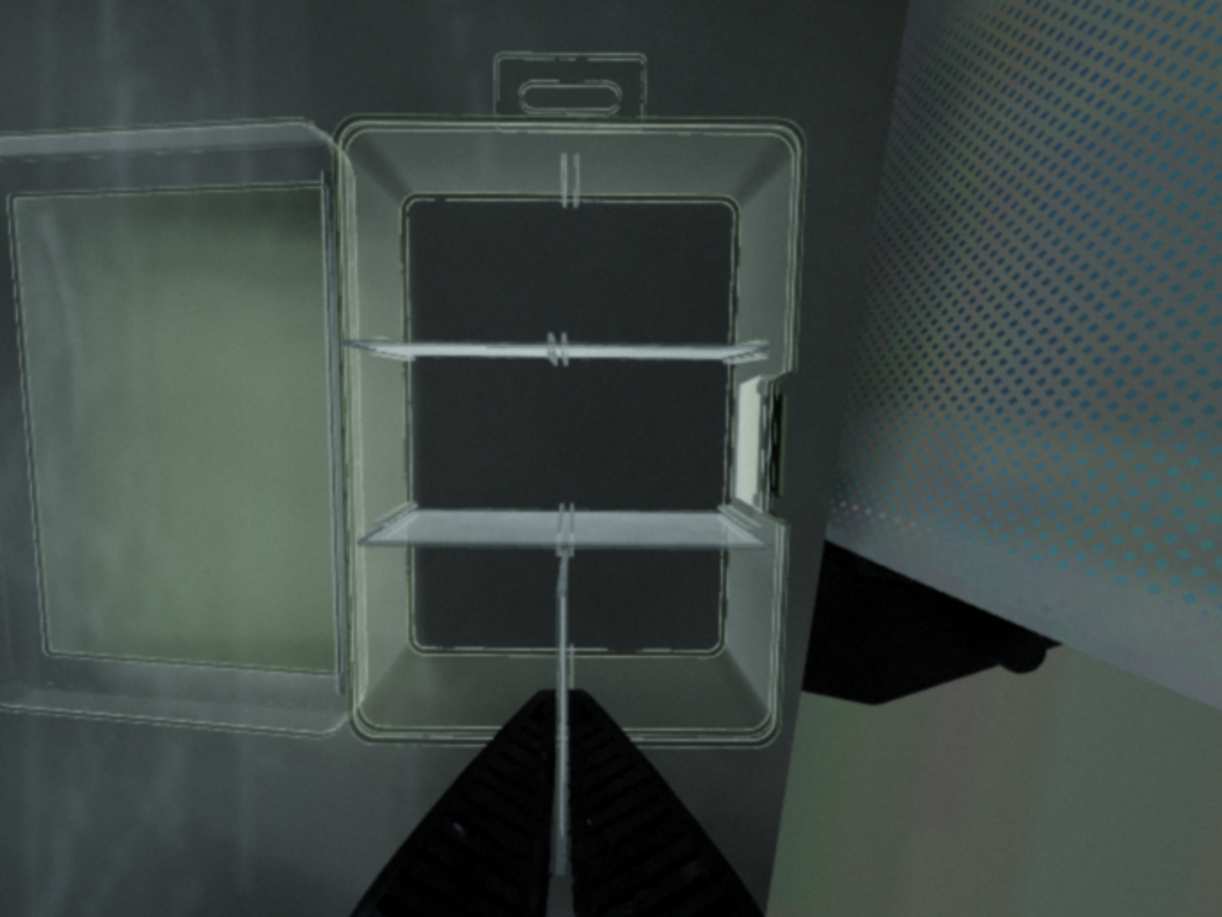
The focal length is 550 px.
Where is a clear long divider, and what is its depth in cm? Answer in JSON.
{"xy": [494, 525], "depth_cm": 16.6}
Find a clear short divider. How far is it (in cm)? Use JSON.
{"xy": [560, 786], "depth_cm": 9.9}
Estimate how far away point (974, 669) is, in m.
0.664
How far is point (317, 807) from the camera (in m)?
0.201
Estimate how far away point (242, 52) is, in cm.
17.8
